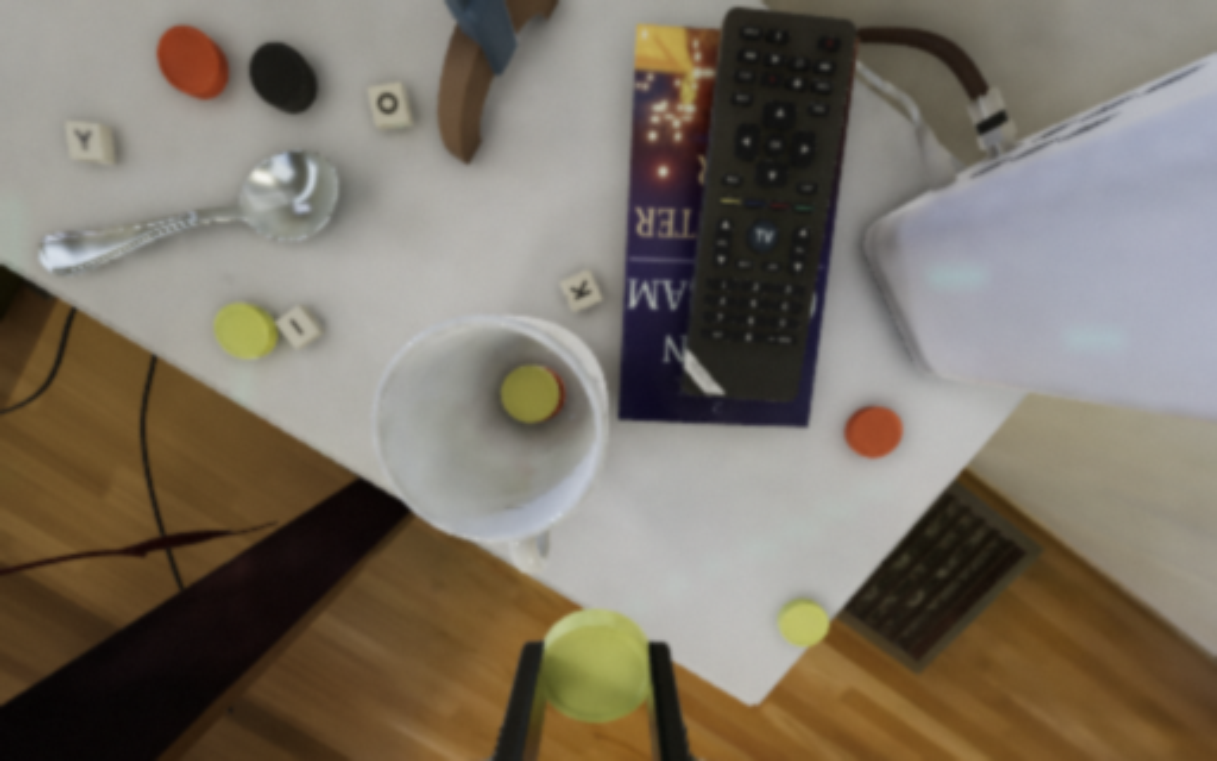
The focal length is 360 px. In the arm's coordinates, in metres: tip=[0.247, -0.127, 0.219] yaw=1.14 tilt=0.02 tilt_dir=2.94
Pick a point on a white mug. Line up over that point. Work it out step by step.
White mug: pixel (440, 384)
Spot straight below the gripper: (603, 480)
Gap right in the picture ≈ -0.074 m
Gap up in the picture ≈ 0.073 m
Picture right, in the arm's axes = (cos(yaw), sin(yaw)) = (cos(1.14), sin(1.14)) = (0.418, 0.909)
Picture up, in the arm's axes = (-sin(yaw), cos(yaw)) = (-0.909, 0.418)
Move = gap right · picture right + gap up · picture up = -0.074 · (0.418, 0.909) + 0.073 · (-0.909, 0.418) = (-0.097, -0.037) m
Goal = tip + move = (0.247, -0.127) + (-0.097, -0.037) = (0.150, -0.164) m
Length of the move = √((-0.097)² + (-0.037)²) = 0.104 m
Lined up to begin with (within 0.02 m)? 0.104 ≥ 0.02, so no
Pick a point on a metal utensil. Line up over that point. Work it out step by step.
Metal utensil: pixel (281, 193)
Spot straight below the gripper: (603, 480)
Gap right in the picture ≈ -0.183 m
Gap up in the picture ≈ 0.172 m
Picture right, in the arm's axes = (cos(yaw), sin(yaw)) = (cos(1.14), sin(1.14)) = (0.418, 0.909)
Picture up, in the arm's axes = (-sin(yaw), cos(yaw)) = (-0.909, 0.418)
Move = gap right · picture right + gap up · picture up = -0.183 · (0.418, 0.909) + 0.172 · (-0.909, 0.418) = (-0.233, -0.094) m
Goal = tip + move = (0.247, -0.127) + (-0.233, -0.094) = (0.014, -0.221) m
Length of the move = √((-0.233)² + (-0.094)²) = 0.251 m
Lined up to begin with (within 0.02 m)? 0.251 ≥ 0.02, so no
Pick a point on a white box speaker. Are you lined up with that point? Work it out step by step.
White box speaker: pixel (1075, 246)
Spot straight below the gripper: (603, 480)
Gap right in the picture ≈ 0.156 m
Gap up in the picture ≈ 0.126 m
Picture right, in the arm's axes = (cos(yaw), sin(yaw)) = (cos(1.14), sin(1.14)) = (0.418, 0.909)
Picture up, in the arm's axes = (-sin(yaw), cos(yaw)) = (-0.909, 0.418)
Move = gap right · picture right + gap up · picture up = 0.156 · (0.418, 0.909) + 0.126 · (-0.909, 0.418) = (-0.049, 0.194) m
Goal = tip + move = (0.247, -0.127) + (-0.049, 0.194) = (0.198, 0.067) m
Length of the move = √((-0.049)² + 0.194²) = 0.200 m
Lined up (within 0.02 m)? 0.200 ≥ 0.02, so no
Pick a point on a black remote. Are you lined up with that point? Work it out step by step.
Black remote: pixel (757, 153)
Spot straight below the gripper: (603, 480)
Gap right in the picture ≈ 0.066 m
Gap up in the picture ≈ 0.171 m
Picture right, in the arm's axes = (cos(yaw), sin(yaw)) = (cos(1.14), sin(1.14)) = (0.418, 0.909)
Picture up, in the arm's axes = (-sin(yaw), cos(yaw)) = (-0.909, 0.418)
Move = gap right · picture right + gap up · picture up = 0.066 · (0.418, 0.909) + 0.171 · (-0.909, 0.418) = (-0.128, 0.131) m
Goal = tip + move = (0.247, -0.127) + (-0.128, 0.131) = (0.119, 0.004) m
Length of the move = √((-0.128)² + 0.131²) = 0.183 m
Lined up (within 0.02 m)? 0.183 ≥ 0.02, so no
